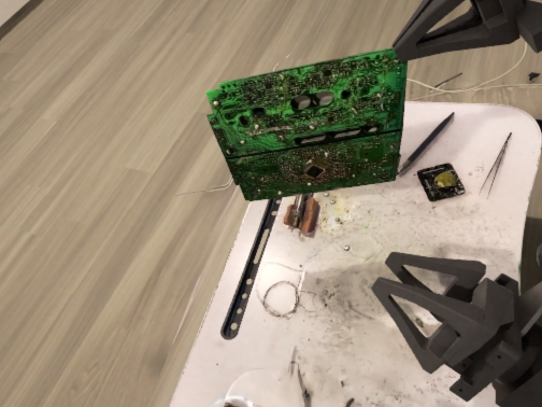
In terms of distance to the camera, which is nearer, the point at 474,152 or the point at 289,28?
the point at 474,152

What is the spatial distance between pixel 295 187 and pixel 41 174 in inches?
42.17

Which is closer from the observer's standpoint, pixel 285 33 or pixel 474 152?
pixel 474 152

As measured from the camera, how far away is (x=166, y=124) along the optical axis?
116.2 cm

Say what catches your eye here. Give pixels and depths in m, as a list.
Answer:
- black hobby knife (433, 136): 0.576 m
- green circuit board (329, 117): 0.349 m
- black rosin tray (444, 182): 0.525 m

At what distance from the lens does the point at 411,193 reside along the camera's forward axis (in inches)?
21.22

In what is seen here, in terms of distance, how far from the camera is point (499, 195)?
0.506m

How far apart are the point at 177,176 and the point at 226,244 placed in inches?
11.11

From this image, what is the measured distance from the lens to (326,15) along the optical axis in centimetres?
127.8

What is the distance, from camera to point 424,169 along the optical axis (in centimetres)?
55.1

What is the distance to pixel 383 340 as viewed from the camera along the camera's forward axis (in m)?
0.438

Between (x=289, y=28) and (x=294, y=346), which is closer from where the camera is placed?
(x=294, y=346)

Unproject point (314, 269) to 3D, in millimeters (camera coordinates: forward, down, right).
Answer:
(508, 91, 59)

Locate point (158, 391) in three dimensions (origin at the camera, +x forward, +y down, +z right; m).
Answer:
(0.710, 0.366, -0.219)

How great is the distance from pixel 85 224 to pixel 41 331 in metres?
0.288

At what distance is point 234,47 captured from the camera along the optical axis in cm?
130.5

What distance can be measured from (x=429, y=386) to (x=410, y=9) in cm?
115.2

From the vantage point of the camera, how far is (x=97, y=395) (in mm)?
733
